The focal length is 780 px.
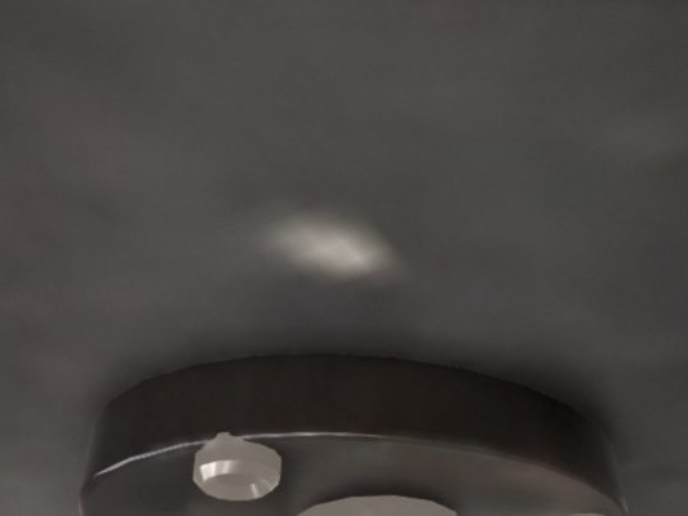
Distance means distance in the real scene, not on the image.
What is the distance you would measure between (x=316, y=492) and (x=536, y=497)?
26mm

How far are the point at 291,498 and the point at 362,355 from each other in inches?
0.79

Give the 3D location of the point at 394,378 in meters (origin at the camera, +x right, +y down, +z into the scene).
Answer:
(0.005, 0.013, 0.082)

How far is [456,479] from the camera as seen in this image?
0.283 feet

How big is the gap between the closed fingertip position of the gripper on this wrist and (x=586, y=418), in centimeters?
3.3

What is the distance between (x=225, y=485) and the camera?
0.081m

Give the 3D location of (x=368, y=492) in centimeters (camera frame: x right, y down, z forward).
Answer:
(0.3, 2.7, 8.9)

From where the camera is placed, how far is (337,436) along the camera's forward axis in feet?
0.255

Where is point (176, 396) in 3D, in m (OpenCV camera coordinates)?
(-0.018, 0.015, 0.083)

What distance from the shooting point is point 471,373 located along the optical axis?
0.086m

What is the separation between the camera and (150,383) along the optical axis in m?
0.086

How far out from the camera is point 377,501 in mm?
89

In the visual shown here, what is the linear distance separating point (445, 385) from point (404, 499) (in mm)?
16

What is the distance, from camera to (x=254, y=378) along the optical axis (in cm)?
8.2

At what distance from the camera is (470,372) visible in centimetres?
8.6

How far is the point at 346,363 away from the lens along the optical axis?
8.3cm

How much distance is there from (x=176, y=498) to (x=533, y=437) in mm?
41

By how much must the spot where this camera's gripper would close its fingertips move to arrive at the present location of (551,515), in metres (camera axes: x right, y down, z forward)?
(0.025, -0.003, 0.001)

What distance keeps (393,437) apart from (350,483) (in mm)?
12

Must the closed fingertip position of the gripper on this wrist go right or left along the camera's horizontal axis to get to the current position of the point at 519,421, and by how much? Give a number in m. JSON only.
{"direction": "right", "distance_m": 0.019}

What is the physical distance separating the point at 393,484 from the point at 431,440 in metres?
0.011
